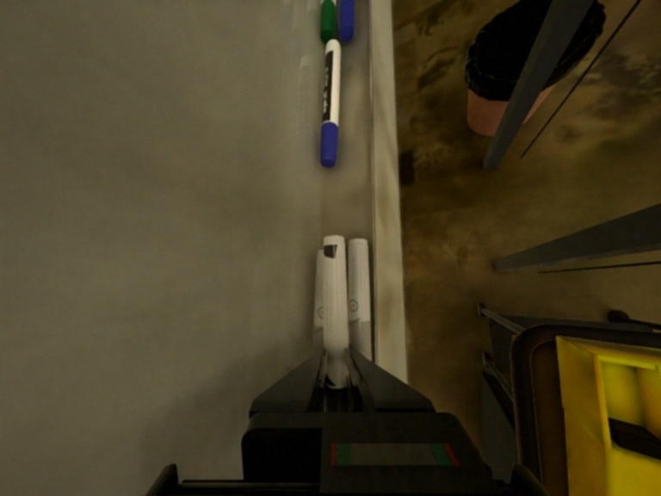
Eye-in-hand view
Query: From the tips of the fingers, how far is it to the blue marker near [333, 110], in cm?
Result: 21.9 centimeters
